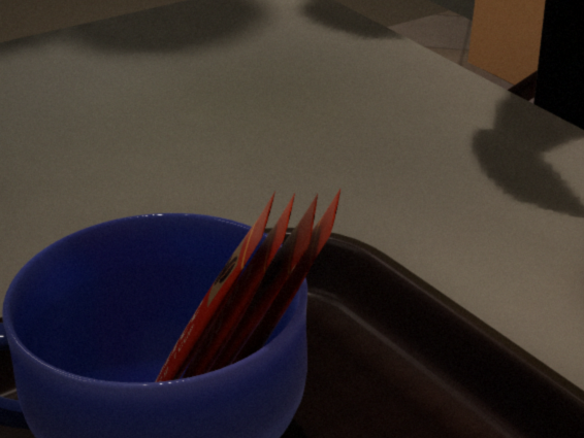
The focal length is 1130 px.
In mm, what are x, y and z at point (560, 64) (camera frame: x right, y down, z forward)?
(364, -210, 1527)

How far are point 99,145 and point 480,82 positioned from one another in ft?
0.661

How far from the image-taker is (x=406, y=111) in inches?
22.23

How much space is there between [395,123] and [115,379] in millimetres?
241

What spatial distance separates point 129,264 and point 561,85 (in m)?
1.264

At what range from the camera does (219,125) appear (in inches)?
21.83

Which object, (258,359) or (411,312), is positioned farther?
(411,312)

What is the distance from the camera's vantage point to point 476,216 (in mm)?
477

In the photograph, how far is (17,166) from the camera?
0.521 meters

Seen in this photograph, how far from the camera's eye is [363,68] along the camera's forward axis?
2.004 ft

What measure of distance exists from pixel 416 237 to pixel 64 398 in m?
0.207

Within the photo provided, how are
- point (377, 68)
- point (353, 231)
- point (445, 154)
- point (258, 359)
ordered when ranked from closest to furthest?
point (258, 359) → point (353, 231) → point (445, 154) → point (377, 68)

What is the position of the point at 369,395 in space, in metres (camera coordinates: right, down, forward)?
(0.026, 0.059, 0.375)

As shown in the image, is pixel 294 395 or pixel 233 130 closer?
pixel 294 395

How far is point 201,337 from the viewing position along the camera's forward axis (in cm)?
30.8

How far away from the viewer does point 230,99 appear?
58.0cm

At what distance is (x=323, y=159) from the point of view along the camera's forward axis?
52.3cm

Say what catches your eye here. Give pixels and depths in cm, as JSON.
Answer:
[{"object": "coffee sachet", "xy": [185, 352], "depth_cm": 31.2}]
